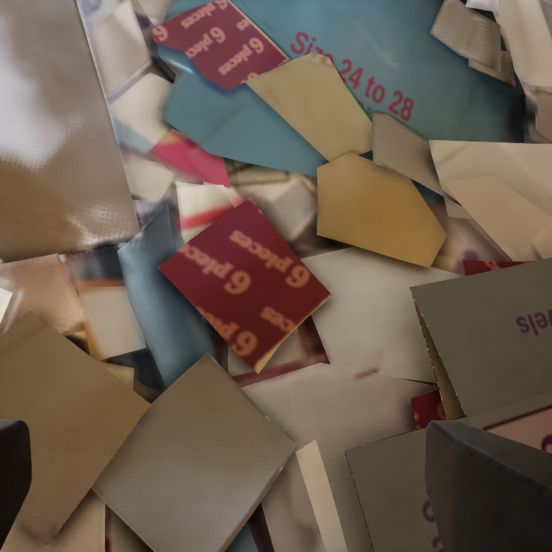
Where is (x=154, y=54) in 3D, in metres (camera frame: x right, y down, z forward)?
(-0.089, -0.161, 0.413)

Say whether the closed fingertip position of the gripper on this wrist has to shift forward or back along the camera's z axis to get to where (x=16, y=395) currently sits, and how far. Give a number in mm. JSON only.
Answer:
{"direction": "forward", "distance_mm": 175}

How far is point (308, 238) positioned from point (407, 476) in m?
0.17

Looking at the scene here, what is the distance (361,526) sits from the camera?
31.3cm

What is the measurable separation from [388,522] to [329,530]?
4.1 centimetres

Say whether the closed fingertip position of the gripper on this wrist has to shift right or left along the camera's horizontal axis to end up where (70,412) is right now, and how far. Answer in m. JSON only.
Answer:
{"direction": "left", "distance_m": 0.090}

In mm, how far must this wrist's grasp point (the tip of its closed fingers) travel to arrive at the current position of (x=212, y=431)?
221

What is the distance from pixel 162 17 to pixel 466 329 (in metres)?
0.32

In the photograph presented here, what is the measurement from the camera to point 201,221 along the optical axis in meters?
0.37

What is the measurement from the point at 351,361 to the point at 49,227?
197mm

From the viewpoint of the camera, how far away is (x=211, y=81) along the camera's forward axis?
0.41m

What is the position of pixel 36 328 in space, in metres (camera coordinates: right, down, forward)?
(-0.117, 0.025, 0.276)

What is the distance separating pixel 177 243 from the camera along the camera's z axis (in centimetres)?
36.5

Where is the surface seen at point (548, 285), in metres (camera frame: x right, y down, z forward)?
(0.180, 0.006, 0.375)

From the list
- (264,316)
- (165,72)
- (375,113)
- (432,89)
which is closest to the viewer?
(264,316)

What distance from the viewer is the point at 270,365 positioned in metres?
0.34

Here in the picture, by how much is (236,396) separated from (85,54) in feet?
0.77

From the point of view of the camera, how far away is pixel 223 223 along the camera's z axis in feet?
1.18

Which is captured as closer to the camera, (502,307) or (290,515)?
(290,515)

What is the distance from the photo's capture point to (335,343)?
35.8 cm

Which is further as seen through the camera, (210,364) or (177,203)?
(177,203)

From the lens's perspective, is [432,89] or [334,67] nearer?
[334,67]

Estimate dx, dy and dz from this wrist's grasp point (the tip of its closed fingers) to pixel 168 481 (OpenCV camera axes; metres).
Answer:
(-0.045, 0.073, 0.191)

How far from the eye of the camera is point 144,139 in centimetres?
37.5

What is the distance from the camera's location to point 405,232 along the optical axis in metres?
0.41

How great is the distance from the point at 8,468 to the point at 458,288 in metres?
0.31

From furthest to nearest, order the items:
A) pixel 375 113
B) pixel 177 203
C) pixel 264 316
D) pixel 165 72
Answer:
pixel 375 113 > pixel 165 72 > pixel 177 203 > pixel 264 316
